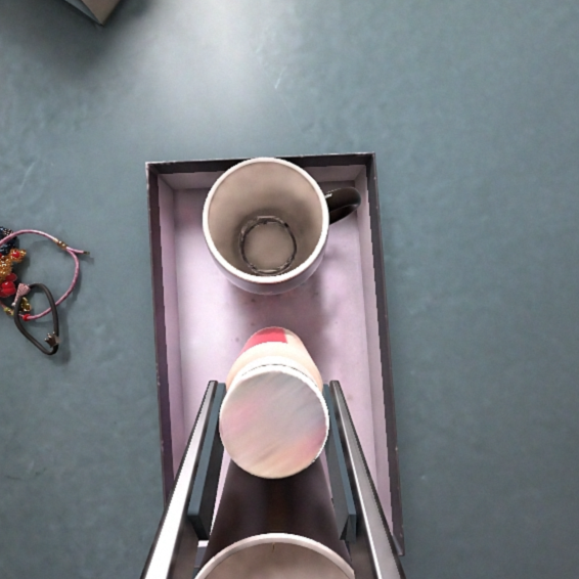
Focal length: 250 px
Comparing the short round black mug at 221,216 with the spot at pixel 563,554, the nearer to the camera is the short round black mug at 221,216.
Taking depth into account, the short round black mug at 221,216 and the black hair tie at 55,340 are 0.172 meters apart.
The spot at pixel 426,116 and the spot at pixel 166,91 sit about 0.233 meters from each other.
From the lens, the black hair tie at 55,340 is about 0.195 meters away.
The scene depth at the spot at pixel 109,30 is 0.214 meters.
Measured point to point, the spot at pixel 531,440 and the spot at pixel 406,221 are 0.221 meters apart.
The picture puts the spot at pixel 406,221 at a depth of 0.229 meters.
